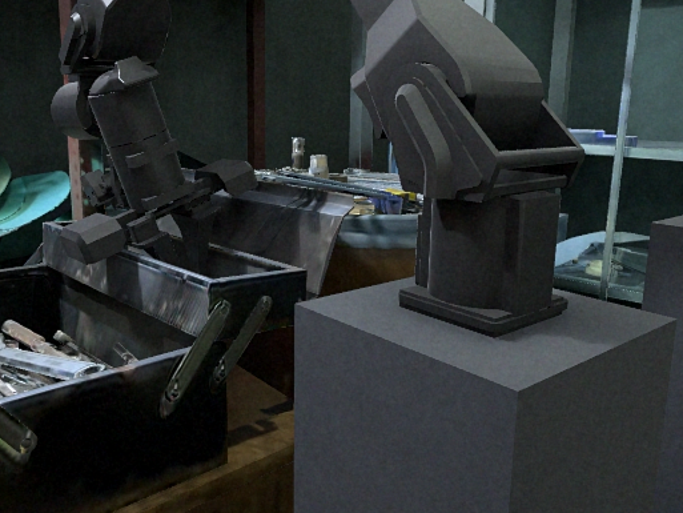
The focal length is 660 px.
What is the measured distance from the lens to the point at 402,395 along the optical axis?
11.89 inches

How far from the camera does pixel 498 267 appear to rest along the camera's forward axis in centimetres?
31.6

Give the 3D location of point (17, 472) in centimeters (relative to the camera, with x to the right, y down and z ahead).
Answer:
(-20.8, 13.9, 42.7)

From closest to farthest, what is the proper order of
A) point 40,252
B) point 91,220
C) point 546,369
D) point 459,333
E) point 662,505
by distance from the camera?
point 546,369, point 459,333, point 91,220, point 662,505, point 40,252

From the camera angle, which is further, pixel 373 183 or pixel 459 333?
pixel 373 183

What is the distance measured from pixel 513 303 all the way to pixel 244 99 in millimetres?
1451

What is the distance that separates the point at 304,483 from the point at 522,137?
22.2 centimetres

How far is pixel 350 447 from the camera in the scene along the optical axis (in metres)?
0.336

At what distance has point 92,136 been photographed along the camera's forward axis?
0.627 meters

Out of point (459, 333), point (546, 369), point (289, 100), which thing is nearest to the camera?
point (546, 369)

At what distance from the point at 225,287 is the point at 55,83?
1.057 m

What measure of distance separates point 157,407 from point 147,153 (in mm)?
226

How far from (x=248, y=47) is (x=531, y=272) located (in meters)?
1.436

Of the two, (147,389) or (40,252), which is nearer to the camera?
(147,389)

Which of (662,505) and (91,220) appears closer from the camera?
(91,220)

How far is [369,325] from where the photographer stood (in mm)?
323

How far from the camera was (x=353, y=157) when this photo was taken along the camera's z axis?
1.314 metres

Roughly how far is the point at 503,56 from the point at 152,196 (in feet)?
1.225

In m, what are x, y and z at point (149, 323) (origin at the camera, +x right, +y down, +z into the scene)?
(-0.178, 0.062, 0.615)

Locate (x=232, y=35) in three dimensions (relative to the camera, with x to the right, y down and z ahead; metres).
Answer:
(-0.268, -0.542, 1.609)

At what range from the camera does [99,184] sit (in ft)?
2.089

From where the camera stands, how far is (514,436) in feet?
0.846

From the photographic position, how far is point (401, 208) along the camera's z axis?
2.311 ft
